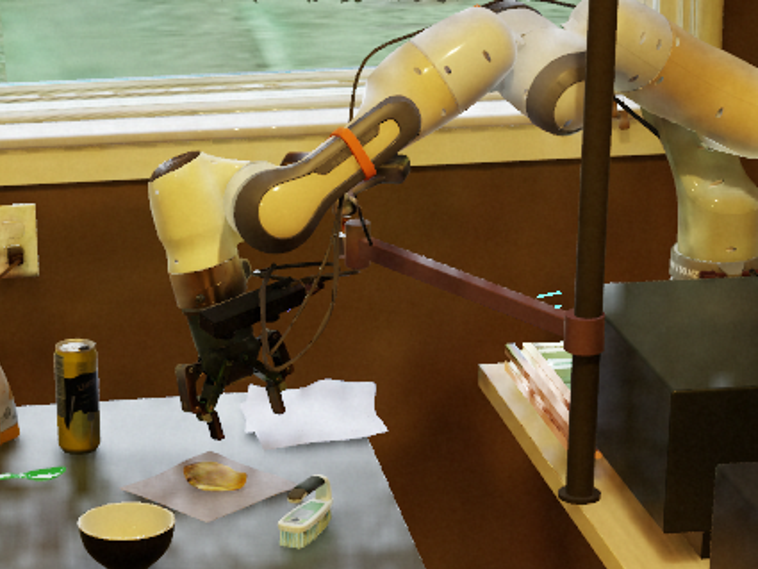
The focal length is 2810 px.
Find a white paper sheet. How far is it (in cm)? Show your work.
Location: (313, 421)
Opposite edges: (246, 419), (374, 402)
Span in pixels = sqrt((374 - 246)^2 + (419 - 402)^2) = 129 px
Real span ≈ 17.8 cm
Depth = focal length * real span / span in pixels = 2810 * 17.8 / 129 = 387.7 cm
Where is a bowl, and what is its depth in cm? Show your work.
Location: (143, 536)
Opposite edges: (82, 540), (171, 540)
Span in pixels = 171 - 82 = 89 px
Real span ≈ 10.4 cm
Depth = focal length * real span / span in pixels = 2810 * 10.4 / 89 = 328.4 cm
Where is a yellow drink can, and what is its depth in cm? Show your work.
Location: (77, 375)
Opposite edges: (74, 339), (79, 454)
Span in pixels = sqrt((79 - 74)^2 + (454 - 339)^2) = 115 px
Real span ≈ 15.2 cm
Depth = focal length * real span / span in pixels = 2810 * 15.2 / 115 = 371.4 cm
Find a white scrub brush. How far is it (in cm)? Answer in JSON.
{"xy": [316, 511], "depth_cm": 341.9}
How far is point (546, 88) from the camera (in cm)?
340.3
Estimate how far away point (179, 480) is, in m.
3.597
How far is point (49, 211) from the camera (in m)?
4.384
